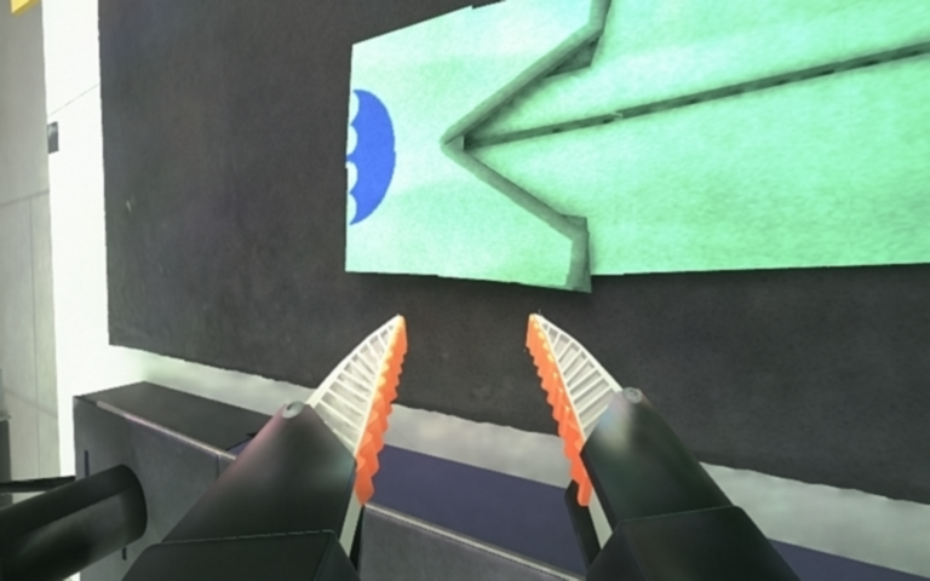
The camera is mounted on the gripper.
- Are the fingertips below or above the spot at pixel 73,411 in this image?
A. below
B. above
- B
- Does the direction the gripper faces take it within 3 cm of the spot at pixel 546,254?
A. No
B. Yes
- A
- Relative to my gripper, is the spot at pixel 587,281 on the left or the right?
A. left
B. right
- B
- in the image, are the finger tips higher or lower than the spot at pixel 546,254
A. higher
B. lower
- B
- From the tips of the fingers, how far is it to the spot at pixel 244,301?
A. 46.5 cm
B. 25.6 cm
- B
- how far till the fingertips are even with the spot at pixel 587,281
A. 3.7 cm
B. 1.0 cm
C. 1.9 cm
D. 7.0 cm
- A
